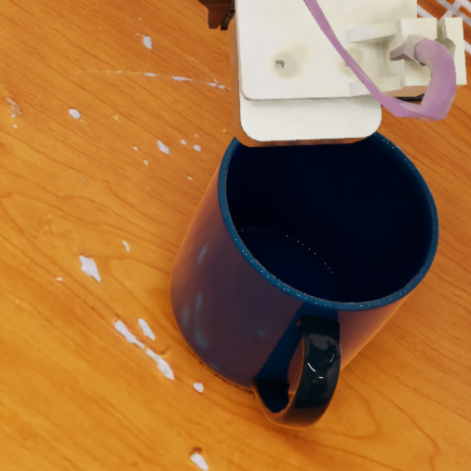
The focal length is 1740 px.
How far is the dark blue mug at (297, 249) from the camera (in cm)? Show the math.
True size ≈ 11.5 cm
Edges: (210, 369), (382, 134)
Size in pixels = √((382 - 210)² + (369 - 134)²) = 291 px
Depth = focal length · true size / size in pixels = 1740 · 11.5 / 291 = 68.8 cm
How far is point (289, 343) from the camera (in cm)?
66.0
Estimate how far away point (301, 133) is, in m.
0.50
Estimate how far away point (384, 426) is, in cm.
71.7
